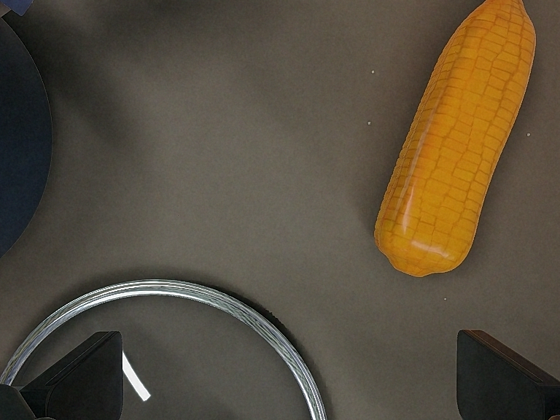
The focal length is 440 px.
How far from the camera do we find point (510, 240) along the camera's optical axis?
22.6 centimetres

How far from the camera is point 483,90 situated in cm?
18.9

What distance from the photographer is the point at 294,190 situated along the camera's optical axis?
227 millimetres

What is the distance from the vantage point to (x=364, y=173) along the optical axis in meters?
0.227

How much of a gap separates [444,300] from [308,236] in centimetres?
7.6

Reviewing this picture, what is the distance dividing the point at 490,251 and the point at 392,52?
11.2cm

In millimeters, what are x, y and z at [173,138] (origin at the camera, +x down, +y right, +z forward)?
(-37, -55, 227)

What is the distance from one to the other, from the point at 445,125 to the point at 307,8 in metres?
0.095

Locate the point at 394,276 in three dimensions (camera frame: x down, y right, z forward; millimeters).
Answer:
(34, 58, 227)

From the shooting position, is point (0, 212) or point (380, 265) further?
point (380, 265)

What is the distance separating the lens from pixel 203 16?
226mm

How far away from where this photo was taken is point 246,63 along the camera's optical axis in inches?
8.92

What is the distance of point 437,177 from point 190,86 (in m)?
0.128

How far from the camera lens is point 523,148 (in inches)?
8.87

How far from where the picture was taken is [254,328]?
21.6 centimetres

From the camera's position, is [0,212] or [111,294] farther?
[111,294]
